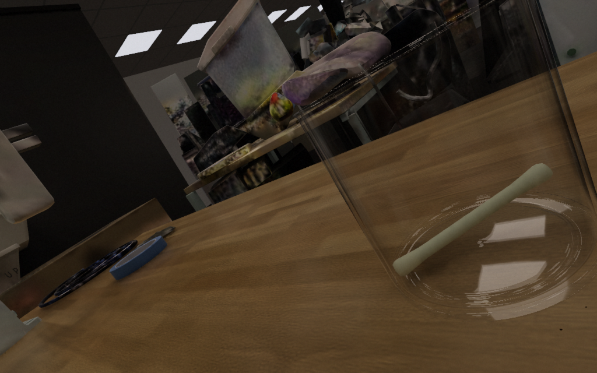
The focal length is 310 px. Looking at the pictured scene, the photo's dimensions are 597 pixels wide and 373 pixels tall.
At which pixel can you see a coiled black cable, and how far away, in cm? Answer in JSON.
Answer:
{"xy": [97, 270], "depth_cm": 71.8}

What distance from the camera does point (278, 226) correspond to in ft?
1.08

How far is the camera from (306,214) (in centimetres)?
31.7

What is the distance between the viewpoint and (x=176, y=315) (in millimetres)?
264

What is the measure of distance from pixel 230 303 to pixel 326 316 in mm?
98

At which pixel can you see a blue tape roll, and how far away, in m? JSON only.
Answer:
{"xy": [149, 253], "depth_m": 0.537}

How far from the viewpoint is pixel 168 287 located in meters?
0.35

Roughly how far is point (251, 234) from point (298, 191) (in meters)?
0.09

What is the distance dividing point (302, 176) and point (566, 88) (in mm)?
317

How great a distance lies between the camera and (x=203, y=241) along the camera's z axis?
454 mm

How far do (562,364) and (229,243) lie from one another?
32.4cm

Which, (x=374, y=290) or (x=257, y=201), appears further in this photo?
(x=257, y=201)

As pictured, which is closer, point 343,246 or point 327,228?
point 343,246

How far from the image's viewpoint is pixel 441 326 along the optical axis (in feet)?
0.39

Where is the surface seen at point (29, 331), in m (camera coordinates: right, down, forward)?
(-0.471, 0.254, 0.551)

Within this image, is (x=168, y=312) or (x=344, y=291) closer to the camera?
(x=344, y=291)

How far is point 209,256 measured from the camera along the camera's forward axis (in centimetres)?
36.9

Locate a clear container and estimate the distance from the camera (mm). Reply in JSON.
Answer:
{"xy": [416, 152], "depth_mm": 91}

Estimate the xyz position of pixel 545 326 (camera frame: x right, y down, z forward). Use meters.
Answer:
(0.077, 0.044, 0.099)

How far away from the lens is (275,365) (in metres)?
0.15
